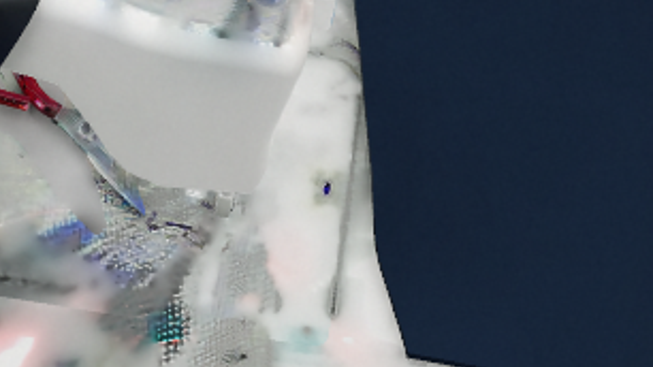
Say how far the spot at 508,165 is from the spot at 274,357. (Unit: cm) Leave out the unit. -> 17
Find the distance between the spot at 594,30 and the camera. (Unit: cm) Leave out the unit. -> 226
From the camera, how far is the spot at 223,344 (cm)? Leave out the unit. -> 215
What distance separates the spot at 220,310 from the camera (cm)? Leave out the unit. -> 216
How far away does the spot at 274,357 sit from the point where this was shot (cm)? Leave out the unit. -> 215
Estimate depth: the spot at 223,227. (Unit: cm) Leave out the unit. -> 219
